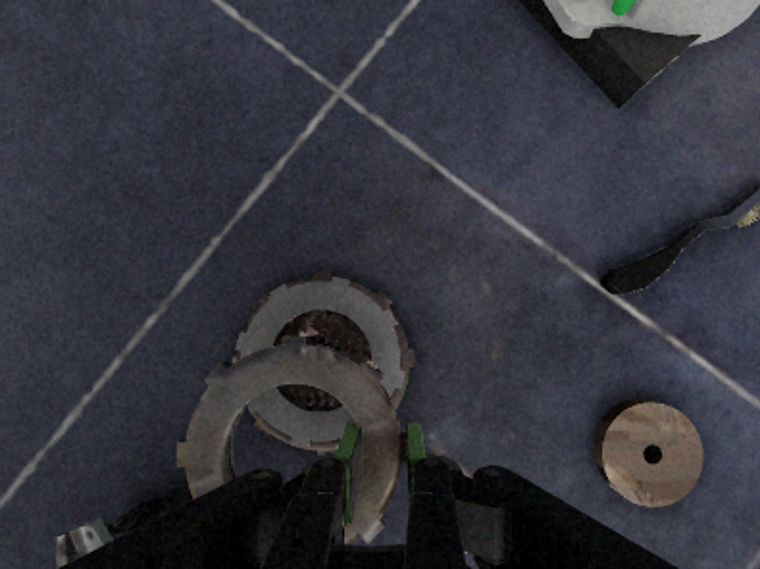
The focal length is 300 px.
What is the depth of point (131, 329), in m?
0.194
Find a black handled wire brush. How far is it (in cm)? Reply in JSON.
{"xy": [737, 210], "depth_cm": 19.4}
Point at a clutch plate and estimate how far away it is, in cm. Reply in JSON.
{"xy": [245, 375], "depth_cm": 13.6}
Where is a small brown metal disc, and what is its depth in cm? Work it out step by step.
Pixel: (651, 418)
Edges: (612, 487), (684, 415)
Size in pixels = √((684 - 612)² + (487 - 415)²) = 102 px
Actual size ≈ 6.5 cm
Depth = focal length · actual size / size in pixels = 300 · 6.5 / 102 = 19.1 cm
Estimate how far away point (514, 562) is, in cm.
8.8
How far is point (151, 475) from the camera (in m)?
0.191
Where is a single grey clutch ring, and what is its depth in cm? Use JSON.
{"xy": [387, 339], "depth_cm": 18.9}
